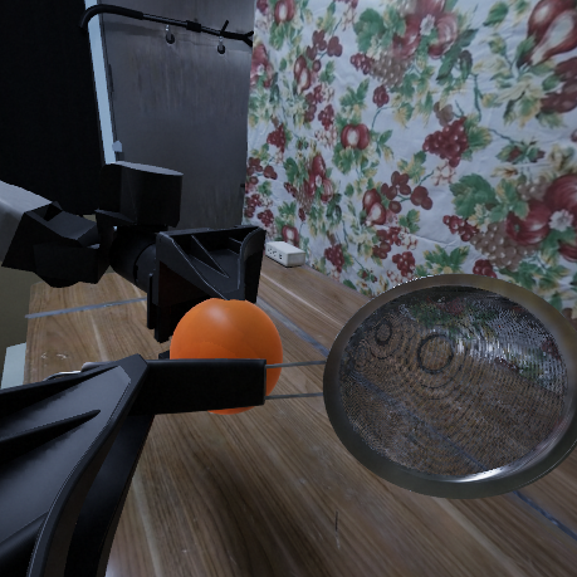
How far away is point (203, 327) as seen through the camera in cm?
21.3

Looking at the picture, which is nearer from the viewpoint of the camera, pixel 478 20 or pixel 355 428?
pixel 355 428

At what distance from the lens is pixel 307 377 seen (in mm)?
598

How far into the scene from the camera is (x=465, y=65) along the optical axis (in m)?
0.622

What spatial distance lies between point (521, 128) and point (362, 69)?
1.304 feet

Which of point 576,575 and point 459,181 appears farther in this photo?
point 459,181

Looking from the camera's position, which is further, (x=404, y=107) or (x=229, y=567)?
(x=404, y=107)

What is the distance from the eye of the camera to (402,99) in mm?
734

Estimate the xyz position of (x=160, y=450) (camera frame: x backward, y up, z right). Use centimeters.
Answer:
(-44.5, -20.0, -15.8)

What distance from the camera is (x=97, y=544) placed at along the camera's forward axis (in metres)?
0.148

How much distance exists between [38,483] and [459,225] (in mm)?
724

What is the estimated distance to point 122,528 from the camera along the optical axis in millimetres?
355

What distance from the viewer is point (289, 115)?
3.480 feet

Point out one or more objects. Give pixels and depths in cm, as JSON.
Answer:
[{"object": "silver sieve", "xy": [229, 384], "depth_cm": 19.3}, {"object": "white power outlet box", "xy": [288, 260], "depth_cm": 110.9}]

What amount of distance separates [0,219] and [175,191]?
0.148 meters

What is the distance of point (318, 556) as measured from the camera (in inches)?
13.36

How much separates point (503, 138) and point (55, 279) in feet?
2.226

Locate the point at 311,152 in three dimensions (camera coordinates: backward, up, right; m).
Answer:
(-1.008, 0.384, 0.065)
